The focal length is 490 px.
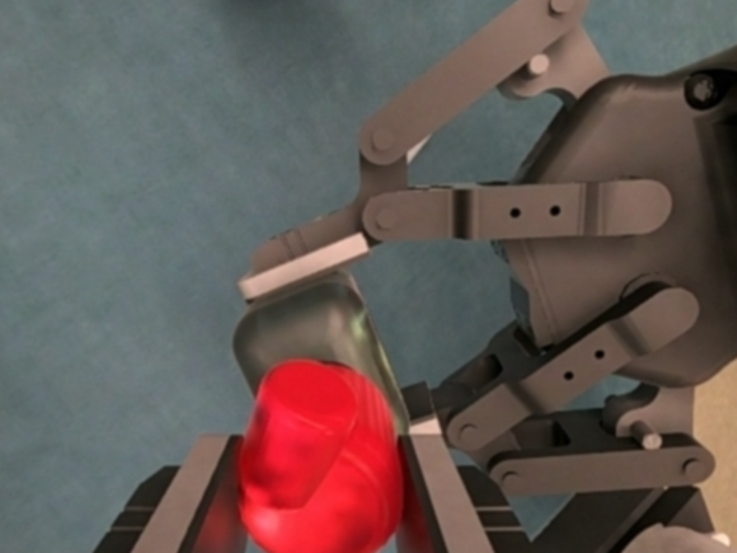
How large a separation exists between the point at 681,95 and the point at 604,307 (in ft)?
0.168

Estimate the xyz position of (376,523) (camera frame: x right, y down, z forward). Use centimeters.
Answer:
(0.1, 3.7, 7.2)

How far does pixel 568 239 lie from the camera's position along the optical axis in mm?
125

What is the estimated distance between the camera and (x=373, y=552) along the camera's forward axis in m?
0.074

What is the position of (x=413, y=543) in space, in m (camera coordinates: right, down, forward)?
(0.006, 0.037, 0.066)

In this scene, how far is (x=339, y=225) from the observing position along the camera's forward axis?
5.07 inches

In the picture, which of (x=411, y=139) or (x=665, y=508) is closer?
(x=411, y=139)

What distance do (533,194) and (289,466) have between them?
0.274 ft

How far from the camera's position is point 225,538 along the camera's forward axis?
6.7 cm

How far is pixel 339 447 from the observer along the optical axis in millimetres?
68

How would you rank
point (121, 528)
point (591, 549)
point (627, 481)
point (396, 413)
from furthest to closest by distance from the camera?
point (591, 549) > point (627, 481) > point (396, 413) > point (121, 528)

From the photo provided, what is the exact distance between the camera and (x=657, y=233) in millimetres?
124

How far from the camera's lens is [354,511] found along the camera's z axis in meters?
0.072

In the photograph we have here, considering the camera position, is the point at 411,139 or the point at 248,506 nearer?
the point at 248,506

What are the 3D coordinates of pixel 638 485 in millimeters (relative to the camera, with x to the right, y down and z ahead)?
(73, 58, 138)

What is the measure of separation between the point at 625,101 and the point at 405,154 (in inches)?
2.01

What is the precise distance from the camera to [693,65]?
4.76 inches

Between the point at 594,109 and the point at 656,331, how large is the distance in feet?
0.178

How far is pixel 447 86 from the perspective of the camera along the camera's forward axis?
0.116 meters

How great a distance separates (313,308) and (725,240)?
0.100 meters

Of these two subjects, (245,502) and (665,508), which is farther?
(665,508)

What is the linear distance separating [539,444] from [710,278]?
6.9 cm

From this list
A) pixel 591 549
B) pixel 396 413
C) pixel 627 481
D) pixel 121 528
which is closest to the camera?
pixel 121 528
